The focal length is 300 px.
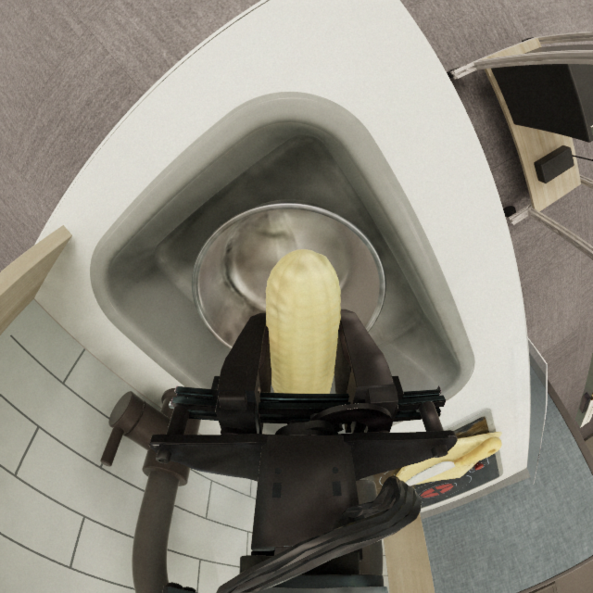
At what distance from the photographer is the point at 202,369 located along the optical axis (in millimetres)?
209

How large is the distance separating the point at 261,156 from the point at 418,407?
0.519 ft

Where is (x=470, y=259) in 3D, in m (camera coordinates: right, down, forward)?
(0.097, -0.020, 0.151)

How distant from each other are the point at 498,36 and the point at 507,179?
42.9 centimetres

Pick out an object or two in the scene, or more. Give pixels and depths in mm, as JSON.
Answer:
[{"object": "yellow corn cob", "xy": [295, 321], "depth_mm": 112}, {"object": "tap spout", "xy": [151, 562], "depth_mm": 108}, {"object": "tap lever", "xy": [127, 407], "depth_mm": 159}, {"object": "toy knife", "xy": [433, 471], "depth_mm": 279}]

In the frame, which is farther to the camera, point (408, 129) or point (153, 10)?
point (153, 10)

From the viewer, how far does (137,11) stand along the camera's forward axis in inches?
17.71

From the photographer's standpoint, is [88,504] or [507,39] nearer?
[88,504]

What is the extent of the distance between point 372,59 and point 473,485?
21.32 inches

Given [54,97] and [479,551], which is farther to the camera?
[54,97]

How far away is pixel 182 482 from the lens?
16.6 centimetres

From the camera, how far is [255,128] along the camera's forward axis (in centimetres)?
11.2

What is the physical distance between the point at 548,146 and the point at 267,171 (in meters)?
0.867

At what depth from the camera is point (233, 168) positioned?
15.6cm

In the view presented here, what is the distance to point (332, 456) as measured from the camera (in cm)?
7.8

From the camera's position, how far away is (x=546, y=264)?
861 millimetres

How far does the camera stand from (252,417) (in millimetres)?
96

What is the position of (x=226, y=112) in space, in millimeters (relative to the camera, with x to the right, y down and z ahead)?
(-30, -78, 111)
